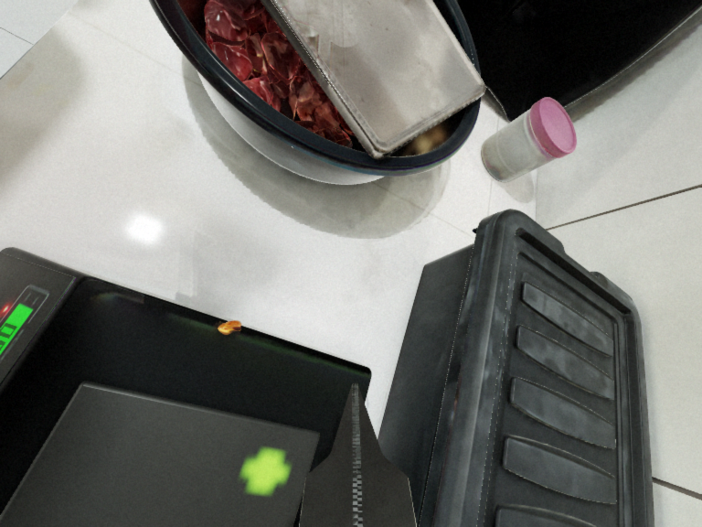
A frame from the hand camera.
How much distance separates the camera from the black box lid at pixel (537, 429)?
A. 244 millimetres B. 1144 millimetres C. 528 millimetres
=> A
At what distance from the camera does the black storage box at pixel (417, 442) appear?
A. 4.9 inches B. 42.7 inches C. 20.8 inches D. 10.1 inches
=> D
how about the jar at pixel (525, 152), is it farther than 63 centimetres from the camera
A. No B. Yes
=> A
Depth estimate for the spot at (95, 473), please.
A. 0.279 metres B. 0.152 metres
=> B
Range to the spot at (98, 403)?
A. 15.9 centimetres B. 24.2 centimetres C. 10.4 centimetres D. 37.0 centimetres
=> A
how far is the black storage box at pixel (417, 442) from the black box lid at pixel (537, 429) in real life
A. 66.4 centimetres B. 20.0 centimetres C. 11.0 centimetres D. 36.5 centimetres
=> C
